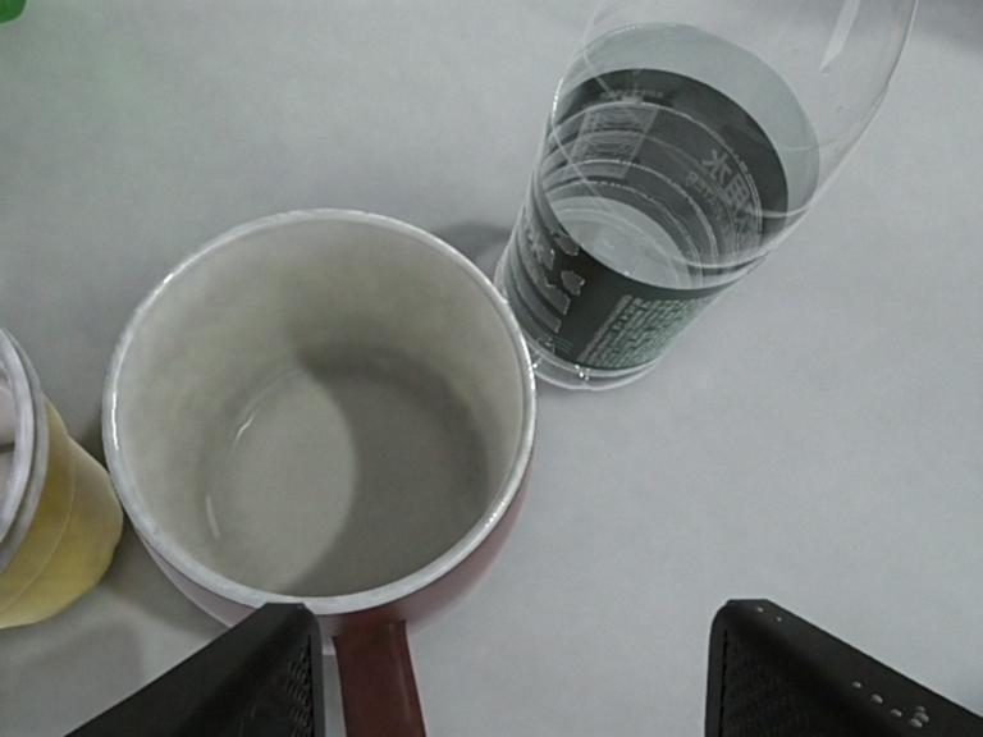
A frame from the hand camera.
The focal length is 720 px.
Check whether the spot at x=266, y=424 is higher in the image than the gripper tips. yep
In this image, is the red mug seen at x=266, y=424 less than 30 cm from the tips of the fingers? yep
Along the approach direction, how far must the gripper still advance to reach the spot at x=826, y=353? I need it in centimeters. 17.9 cm
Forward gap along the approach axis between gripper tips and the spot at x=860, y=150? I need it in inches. 9.0 in
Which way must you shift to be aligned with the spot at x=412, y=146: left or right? left
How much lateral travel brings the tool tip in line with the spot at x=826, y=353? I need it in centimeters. 11.5 cm right
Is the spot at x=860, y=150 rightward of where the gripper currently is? yep
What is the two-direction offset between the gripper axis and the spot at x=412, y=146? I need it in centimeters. 3.1 cm left, then 8.2 cm up
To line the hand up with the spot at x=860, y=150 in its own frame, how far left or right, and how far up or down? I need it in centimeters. 14.6 cm right, then 8.5 cm up
